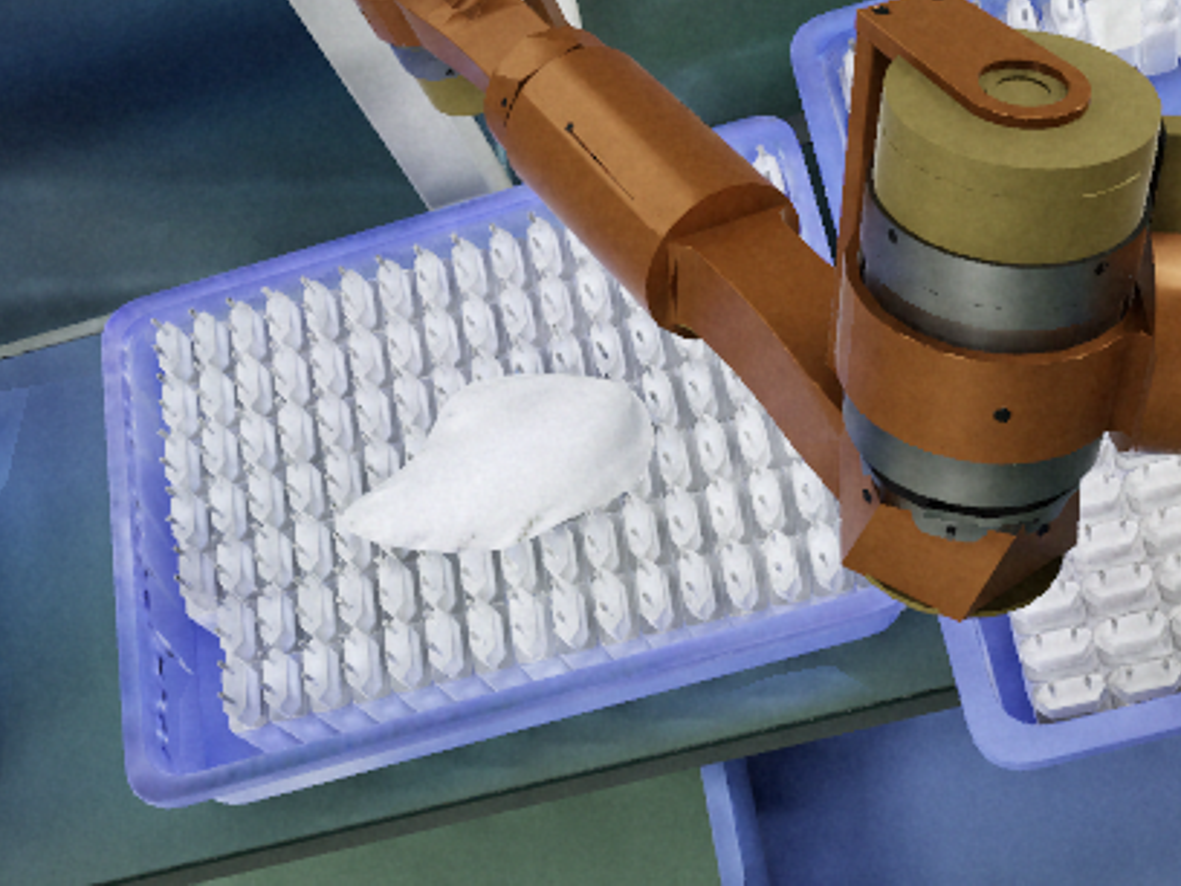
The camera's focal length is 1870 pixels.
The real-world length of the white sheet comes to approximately 18.5 cm.
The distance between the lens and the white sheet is 105.2 cm.
